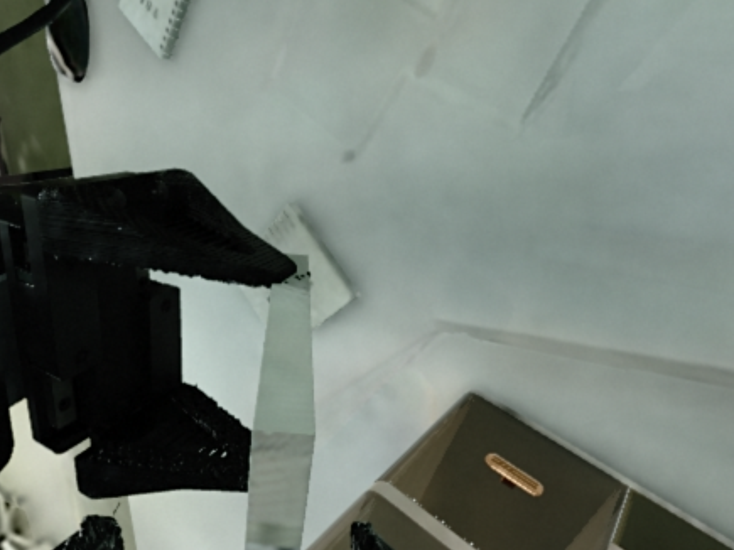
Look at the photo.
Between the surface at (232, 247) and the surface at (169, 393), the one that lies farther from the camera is the surface at (169, 393).
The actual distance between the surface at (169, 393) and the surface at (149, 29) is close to 393 mm.
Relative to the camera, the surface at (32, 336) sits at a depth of 169 mm.
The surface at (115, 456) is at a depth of 182 mm.
